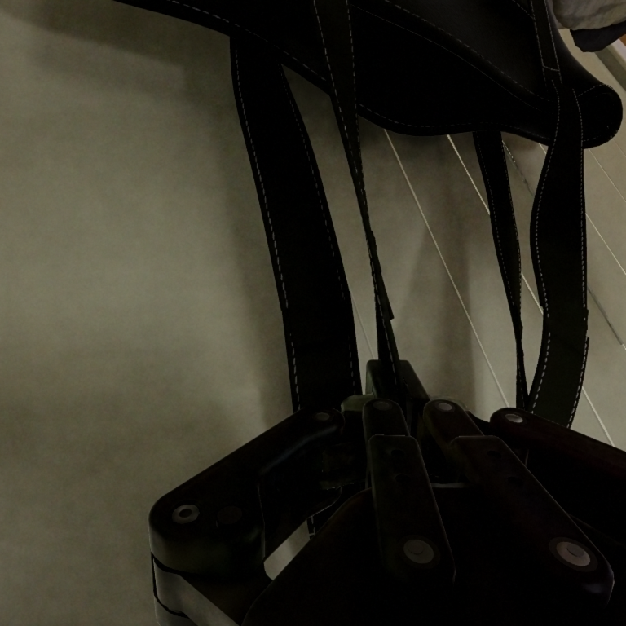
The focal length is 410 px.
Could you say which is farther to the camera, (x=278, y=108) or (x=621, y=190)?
(x=621, y=190)

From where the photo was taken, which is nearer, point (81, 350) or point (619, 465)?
point (619, 465)

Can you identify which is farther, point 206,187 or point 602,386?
point 602,386

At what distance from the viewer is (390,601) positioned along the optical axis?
66 millimetres

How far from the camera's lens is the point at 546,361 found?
0.190 metres

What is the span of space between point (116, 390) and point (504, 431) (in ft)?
0.493

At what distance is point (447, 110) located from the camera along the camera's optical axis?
1.086 feet

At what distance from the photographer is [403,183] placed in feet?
1.055

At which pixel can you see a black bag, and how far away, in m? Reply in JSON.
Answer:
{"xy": [530, 80], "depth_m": 0.313}

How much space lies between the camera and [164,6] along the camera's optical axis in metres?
0.199

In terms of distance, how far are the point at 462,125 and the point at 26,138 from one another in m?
0.294

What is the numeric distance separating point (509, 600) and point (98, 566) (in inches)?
5.56

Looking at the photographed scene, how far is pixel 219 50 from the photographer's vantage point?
30.9cm

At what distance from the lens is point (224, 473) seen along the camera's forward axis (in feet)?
0.304

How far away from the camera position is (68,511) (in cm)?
14.9

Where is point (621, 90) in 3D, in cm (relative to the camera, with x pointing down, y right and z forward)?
(-36.8, 51.2, 67.4)

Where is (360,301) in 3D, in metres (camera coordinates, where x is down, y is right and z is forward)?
(-0.007, 0.029, 0.249)

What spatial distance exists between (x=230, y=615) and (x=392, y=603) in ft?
0.091
